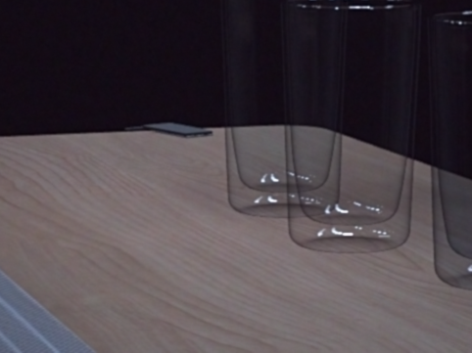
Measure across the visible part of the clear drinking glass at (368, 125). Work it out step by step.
Real span ≈ 5.8 cm
Opposite edges: (284, 125), (415, 125)
Apparent span = 415 - 284 = 131 px
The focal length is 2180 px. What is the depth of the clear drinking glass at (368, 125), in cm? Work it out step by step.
Distance from the camera = focal length × real span / apparent span = 2180 × 5.8 / 131 = 96.5 cm
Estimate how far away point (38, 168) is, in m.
1.220
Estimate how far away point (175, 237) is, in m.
1.008
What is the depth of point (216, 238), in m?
1.006
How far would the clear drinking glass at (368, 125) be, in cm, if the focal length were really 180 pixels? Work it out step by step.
Distance from the camera = focal length × real span / apparent span = 180 × 5.8 / 131 = 8.0 cm
